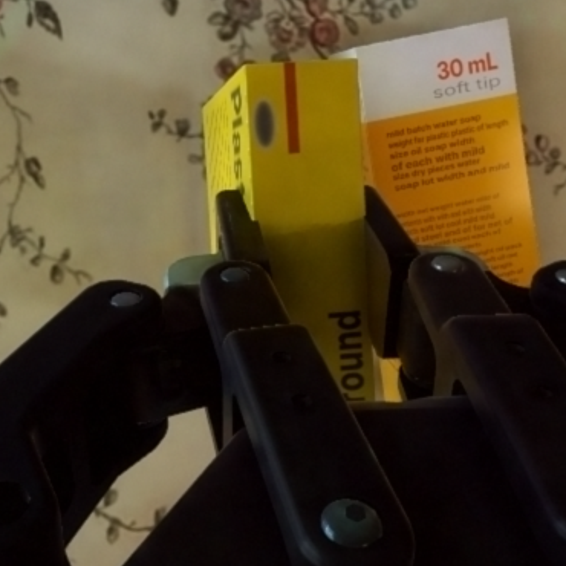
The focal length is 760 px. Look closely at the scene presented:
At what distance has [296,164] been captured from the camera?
0.496ft

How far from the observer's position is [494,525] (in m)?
0.09

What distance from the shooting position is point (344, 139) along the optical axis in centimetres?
15.2

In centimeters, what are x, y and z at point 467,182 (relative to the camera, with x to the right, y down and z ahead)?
(5.7, -3.2, 24.8)

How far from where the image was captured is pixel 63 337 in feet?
0.36

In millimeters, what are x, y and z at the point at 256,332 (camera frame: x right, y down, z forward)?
(-4, 7, 105)

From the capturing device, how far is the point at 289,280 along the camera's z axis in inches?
6.06

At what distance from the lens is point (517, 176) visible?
0.821 feet

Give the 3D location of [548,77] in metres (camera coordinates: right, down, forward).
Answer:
(0.094, -0.074, 0.284)

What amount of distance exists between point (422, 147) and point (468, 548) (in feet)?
0.57

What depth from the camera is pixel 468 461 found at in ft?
0.31

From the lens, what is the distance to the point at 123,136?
0.26 m

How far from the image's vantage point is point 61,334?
11.0cm
